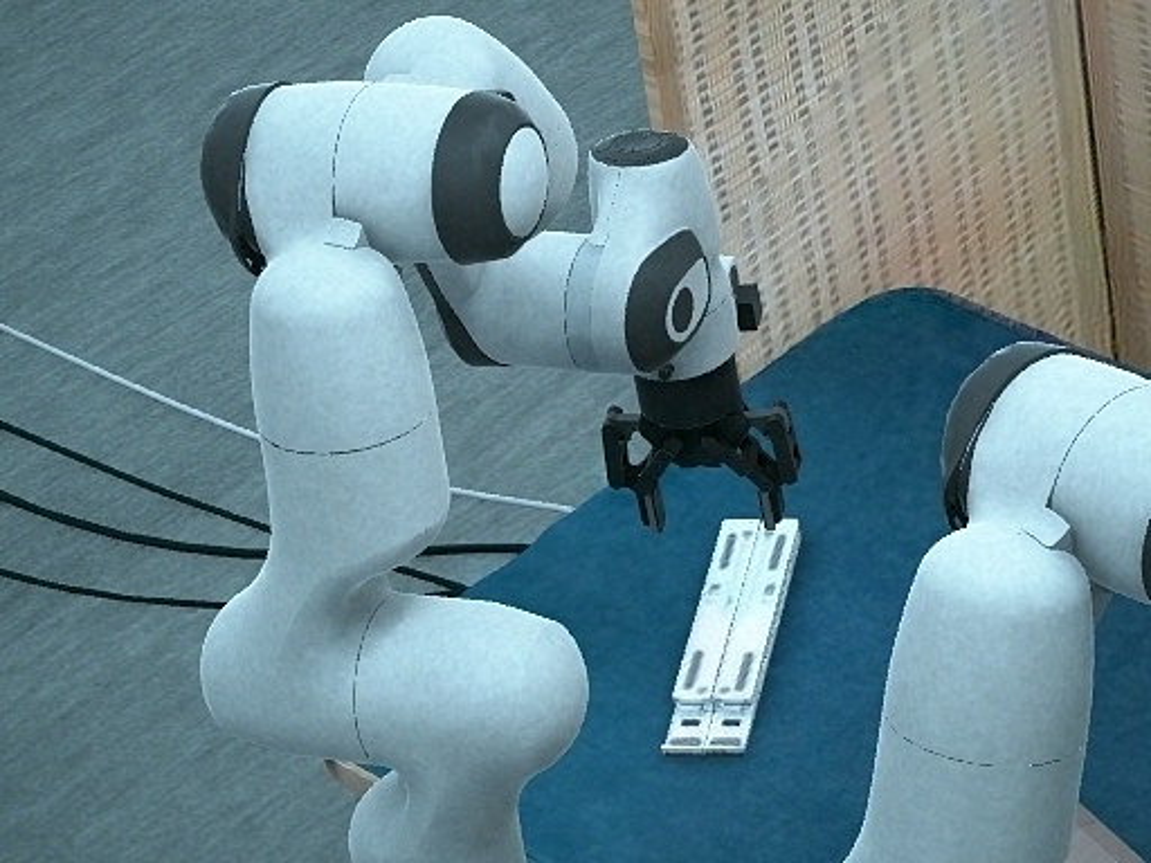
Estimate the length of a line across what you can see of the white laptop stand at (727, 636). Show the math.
Physical size ≈ 6.6 cm
Endpoints: (692, 627), (772, 649)
Size in the image = √((772 - 692)² + (649 - 627)²) = 83 px
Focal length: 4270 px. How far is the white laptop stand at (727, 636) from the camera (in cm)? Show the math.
Distance from the camera = focal length · physical size / size in the image = 4270 · 6.6 / 83 = 339.5 cm
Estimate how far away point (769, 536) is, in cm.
331.7
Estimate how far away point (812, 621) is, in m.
3.245
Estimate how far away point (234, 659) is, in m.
2.687
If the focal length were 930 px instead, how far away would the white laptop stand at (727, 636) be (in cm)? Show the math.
Distance from the camera = focal length · physical size / size in the image = 930 · 6.6 / 83 = 74.0 cm
